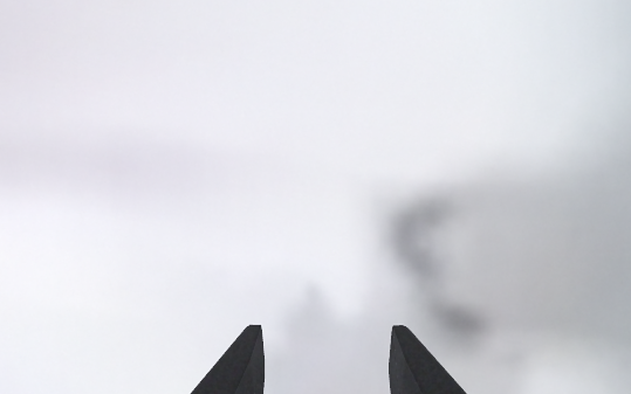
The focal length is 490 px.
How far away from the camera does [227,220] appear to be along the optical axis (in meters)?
0.174

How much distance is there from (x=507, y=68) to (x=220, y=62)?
0.088m

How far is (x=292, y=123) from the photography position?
160 mm

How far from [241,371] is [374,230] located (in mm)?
99

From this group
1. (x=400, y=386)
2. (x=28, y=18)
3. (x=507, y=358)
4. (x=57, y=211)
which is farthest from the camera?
(x=507, y=358)

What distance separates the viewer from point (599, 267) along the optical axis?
0.594 ft

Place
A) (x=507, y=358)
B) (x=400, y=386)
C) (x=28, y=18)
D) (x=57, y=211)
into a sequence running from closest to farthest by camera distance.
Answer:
1. (x=400, y=386)
2. (x=28, y=18)
3. (x=57, y=211)
4. (x=507, y=358)

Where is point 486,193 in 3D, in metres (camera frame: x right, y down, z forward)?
(0.058, -0.001, 0.170)

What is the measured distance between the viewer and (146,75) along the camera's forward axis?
0.154m

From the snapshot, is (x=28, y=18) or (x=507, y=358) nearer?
(x=28, y=18)

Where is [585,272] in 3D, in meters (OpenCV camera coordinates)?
(0.099, 0.028, 0.182)

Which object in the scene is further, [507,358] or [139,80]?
[507,358]

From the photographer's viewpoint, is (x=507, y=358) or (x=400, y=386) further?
(x=507, y=358)

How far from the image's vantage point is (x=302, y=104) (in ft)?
0.518

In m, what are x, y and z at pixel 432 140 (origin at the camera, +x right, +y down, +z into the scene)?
(0.038, -0.018, 0.163)

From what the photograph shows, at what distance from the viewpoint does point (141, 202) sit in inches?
6.75

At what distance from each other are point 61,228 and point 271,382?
0.103m

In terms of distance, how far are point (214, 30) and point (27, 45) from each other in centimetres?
5.8

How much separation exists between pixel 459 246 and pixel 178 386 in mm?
129

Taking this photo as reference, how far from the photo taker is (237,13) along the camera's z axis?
14.7cm

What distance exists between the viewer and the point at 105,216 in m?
0.174

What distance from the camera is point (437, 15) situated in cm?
14.8

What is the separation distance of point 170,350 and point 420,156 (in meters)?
0.125
